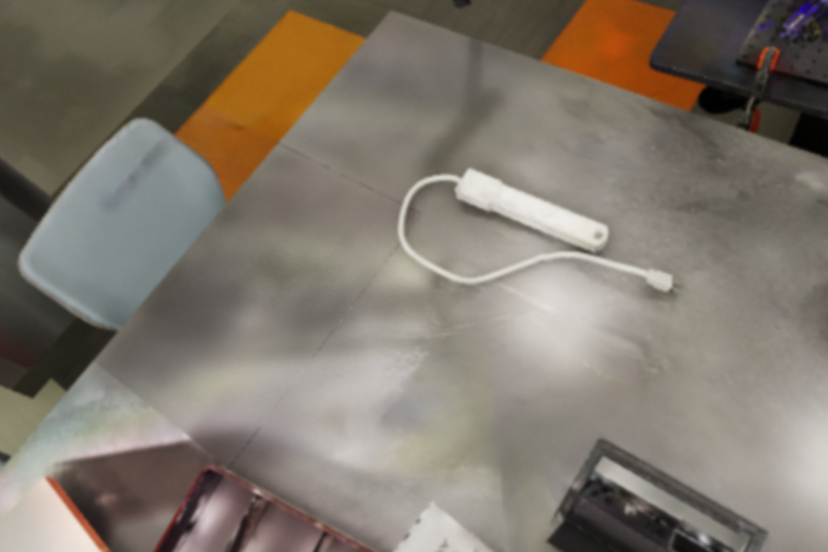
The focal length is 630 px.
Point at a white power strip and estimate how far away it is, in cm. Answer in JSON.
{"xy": [471, 186], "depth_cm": 103.5}
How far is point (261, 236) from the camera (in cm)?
112.6
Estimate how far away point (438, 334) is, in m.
0.98
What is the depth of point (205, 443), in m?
0.98
